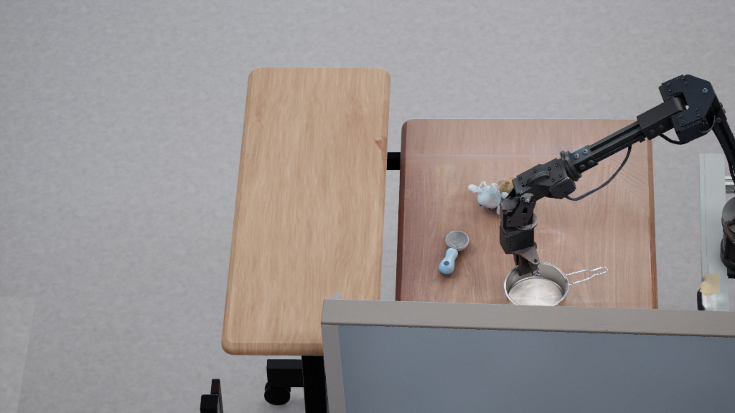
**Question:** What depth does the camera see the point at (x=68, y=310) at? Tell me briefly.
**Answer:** Maybe 17.0 ft.

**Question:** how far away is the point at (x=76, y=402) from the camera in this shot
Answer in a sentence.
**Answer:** It's about 16.5 ft away.

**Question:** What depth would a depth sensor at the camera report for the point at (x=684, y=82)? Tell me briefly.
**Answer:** 13.4 ft from the camera.

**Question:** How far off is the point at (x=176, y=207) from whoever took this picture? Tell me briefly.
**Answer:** Looks like 17.7 ft.

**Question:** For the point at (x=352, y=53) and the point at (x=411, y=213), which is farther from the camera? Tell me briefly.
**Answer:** The point at (x=352, y=53).

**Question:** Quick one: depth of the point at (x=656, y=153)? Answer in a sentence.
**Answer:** The camera is 17.9 ft from the point at (x=656, y=153).

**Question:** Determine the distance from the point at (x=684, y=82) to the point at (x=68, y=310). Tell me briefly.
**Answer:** About 5.1 ft.

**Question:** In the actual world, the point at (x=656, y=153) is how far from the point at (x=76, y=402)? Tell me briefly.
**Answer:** Close to 4.1 ft.

